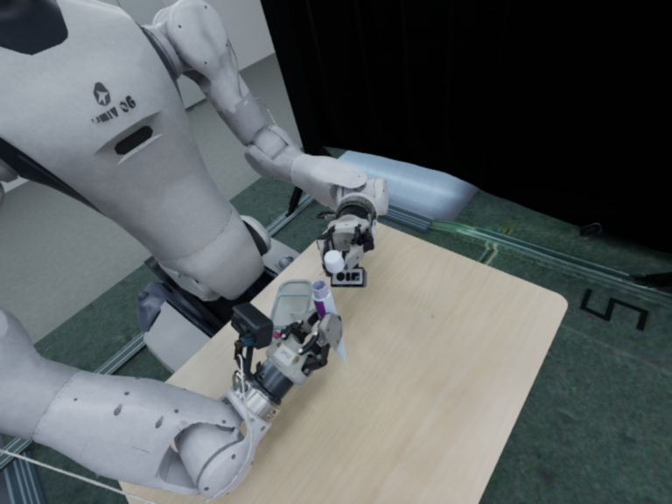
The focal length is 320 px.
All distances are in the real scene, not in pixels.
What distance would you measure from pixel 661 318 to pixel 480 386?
42.77 inches

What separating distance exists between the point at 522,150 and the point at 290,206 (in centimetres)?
125.3

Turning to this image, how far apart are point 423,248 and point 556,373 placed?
0.741 m

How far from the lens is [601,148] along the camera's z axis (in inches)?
48.58

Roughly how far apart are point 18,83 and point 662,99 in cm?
164.1

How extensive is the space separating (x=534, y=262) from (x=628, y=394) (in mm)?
570

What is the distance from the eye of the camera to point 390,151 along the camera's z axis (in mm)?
2126

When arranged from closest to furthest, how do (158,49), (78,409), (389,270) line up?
(78,409)
(158,49)
(389,270)

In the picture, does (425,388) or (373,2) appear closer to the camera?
(425,388)

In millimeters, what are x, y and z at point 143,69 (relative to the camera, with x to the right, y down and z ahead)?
(-311, -294, 510)

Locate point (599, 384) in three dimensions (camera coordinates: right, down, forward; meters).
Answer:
(0.875, 0.440, 1.050)

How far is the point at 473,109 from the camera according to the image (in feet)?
4.959

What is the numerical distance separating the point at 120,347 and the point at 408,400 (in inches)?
60.21

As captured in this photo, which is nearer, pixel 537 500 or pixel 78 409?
pixel 78 409

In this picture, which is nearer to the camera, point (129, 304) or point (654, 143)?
point (654, 143)

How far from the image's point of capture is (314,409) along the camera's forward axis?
60.3 cm

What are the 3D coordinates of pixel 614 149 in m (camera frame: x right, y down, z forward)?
(1.058, -0.390, 1.202)

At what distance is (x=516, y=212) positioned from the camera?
5.356 ft

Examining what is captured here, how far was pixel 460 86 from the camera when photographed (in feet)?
4.776

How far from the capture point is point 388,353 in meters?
0.649

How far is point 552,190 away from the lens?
1484mm

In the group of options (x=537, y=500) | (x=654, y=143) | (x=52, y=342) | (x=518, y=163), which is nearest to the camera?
(x=537, y=500)

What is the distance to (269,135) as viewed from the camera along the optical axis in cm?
79.1
